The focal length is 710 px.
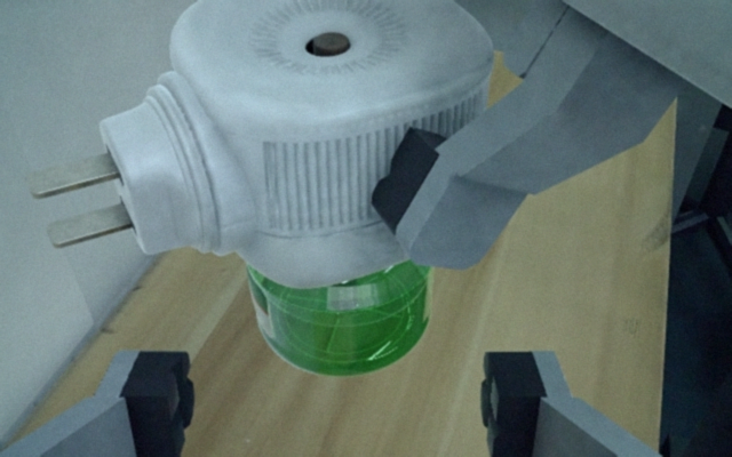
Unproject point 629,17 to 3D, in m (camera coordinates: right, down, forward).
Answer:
(0.029, -0.023, 0.078)

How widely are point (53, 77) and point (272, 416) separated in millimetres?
198

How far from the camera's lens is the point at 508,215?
0.394ft

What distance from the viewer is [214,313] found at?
416 mm

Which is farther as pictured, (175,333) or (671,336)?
(671,336)

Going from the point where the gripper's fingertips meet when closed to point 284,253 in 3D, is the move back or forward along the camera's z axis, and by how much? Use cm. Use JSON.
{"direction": "back", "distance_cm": 2.8}

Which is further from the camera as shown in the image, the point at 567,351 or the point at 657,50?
the point at 567,351

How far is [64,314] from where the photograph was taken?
1.254 ft

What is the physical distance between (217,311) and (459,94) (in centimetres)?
32.1

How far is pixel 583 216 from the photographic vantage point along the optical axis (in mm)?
482

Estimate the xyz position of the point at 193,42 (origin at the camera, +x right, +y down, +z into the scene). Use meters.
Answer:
(-0.031, -0.034, 0.129)

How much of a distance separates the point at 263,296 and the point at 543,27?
0.296 feet

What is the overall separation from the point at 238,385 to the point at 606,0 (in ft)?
1.086

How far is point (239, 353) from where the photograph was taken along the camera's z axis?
1.292 ft

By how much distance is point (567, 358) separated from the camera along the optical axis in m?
0.393

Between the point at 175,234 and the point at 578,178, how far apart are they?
426 millimetres

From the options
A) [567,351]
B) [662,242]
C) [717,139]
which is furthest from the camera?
[717,139]

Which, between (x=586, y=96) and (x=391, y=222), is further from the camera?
(x=391, y=222)

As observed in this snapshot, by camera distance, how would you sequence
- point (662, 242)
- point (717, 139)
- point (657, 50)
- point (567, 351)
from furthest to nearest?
point (717, 139) > point (662, 242) > point (567, 351) > point (657, 50)

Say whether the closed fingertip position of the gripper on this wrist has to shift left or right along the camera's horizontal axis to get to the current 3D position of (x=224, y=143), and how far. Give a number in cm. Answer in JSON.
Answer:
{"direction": "left", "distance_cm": 1.7}

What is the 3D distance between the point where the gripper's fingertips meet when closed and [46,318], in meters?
0.263

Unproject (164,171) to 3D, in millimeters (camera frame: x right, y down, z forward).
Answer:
(-34, -10, 121)

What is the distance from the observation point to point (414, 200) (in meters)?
0.114

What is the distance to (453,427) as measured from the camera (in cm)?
36.0

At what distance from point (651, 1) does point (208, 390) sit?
1.113 ft

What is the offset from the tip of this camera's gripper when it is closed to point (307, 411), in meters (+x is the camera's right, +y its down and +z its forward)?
(-0.024, 0.062, 0.207)

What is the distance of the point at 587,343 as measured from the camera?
400mm
